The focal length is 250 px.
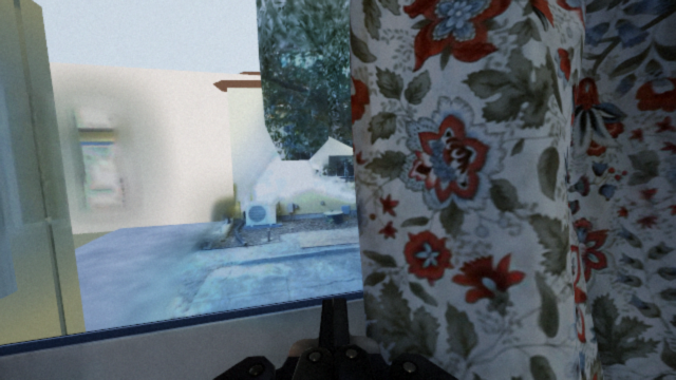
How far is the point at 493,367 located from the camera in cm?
9.4

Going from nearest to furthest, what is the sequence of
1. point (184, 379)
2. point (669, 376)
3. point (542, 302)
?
1. point (542, 302)
2. point (669, 376)
3. point (184, 379)

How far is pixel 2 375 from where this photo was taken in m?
0.175

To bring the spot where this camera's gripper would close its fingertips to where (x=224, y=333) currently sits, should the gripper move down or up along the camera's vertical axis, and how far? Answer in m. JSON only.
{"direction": "down", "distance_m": 0.053}

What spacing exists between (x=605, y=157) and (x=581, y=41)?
8.6cm

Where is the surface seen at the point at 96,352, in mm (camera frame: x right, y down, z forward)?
(-180, 121, 188)

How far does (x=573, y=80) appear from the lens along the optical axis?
10.9cm

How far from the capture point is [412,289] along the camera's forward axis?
106 millimetres

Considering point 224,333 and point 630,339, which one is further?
point 224,333

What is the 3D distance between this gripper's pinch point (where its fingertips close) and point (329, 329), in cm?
2.8

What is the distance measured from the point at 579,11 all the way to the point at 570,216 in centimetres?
11.2

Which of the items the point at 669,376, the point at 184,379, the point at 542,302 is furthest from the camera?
the point at 184,379

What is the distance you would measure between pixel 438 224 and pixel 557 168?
46 mm

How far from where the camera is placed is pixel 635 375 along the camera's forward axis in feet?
0.495

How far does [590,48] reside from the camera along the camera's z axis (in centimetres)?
16.4

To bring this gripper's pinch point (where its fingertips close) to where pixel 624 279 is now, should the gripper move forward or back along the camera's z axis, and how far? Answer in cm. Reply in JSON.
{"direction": "forward", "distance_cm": 2.0}

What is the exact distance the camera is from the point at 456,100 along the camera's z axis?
10.5 cm

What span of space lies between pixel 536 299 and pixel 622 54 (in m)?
0.177

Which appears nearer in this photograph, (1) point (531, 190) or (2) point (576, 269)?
(1) point (531, 190)

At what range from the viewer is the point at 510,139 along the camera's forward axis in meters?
0.096

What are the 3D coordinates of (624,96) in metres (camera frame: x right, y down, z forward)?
(0.178, -0.058, 0.156)

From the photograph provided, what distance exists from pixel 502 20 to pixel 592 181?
0.125 m

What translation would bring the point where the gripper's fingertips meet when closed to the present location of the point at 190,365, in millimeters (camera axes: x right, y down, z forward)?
(-119, 77, 73)

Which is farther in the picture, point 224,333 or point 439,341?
point 224,333

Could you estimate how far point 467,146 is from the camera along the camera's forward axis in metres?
0.102

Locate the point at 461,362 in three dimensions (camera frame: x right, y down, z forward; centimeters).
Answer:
(4.8, 6.7, 9.8)
